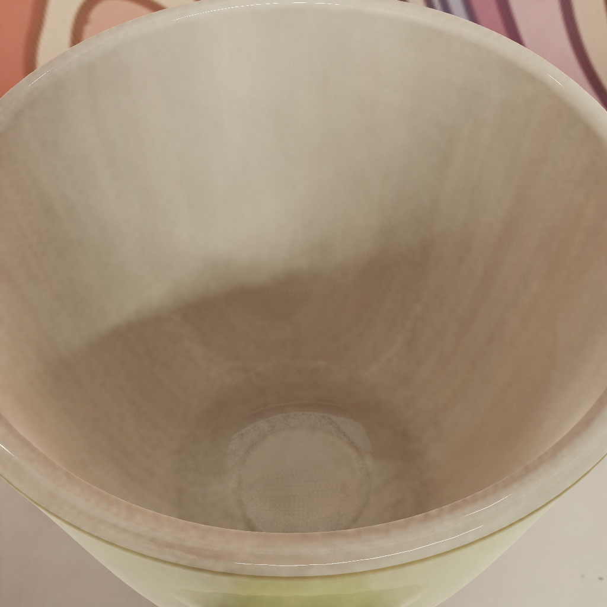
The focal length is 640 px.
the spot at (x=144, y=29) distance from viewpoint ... 9 cm
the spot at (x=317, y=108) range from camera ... 11 cm
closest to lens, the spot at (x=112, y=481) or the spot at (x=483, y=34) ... the spot at (x=483, y=34)
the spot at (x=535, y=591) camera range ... 19 cm
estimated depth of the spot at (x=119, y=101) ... 9 cm
